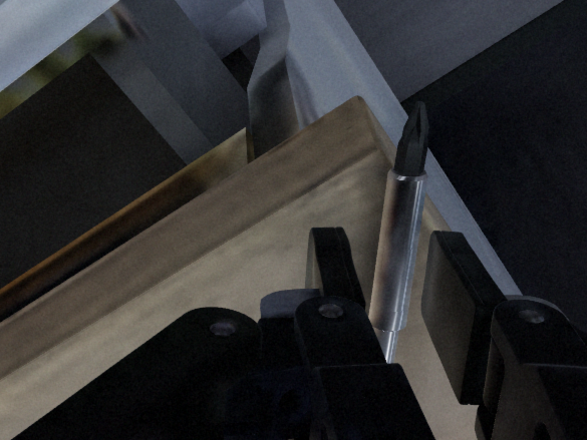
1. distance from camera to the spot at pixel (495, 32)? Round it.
106 cm.
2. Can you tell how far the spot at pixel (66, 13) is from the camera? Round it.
20 cm.
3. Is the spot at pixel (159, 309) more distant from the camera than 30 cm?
No.
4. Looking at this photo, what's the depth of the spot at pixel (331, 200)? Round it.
19 cm.
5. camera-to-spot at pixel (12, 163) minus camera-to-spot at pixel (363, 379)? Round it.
25 cm.
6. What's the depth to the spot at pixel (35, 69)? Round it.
24 cm.
